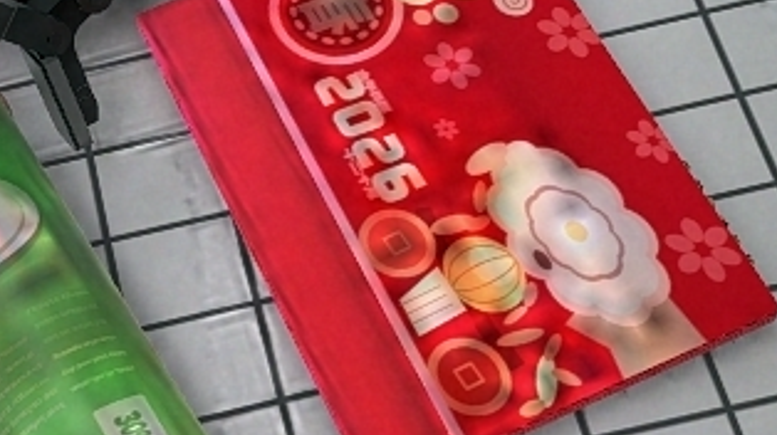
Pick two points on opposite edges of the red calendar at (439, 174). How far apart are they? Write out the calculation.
Real size ≈ 14.8 cm
Edges: (257, 265), (628, 82)
Size in the image = √((628 − 257)² + (265 − 82)²) = 414 px
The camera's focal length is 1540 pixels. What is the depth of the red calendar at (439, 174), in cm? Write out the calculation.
Depth = focal length × real size ÷ size in the image = 1540 × 14.8 ÷ 414 = 55.1 cm
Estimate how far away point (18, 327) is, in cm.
46.8
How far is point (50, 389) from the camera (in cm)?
45.8
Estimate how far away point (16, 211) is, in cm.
49.0
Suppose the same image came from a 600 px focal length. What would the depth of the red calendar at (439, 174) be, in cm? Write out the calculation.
Depth = focal length × real size ÷ size in the image = 600 × 14.8 ÷ 414 = 21.4 cm
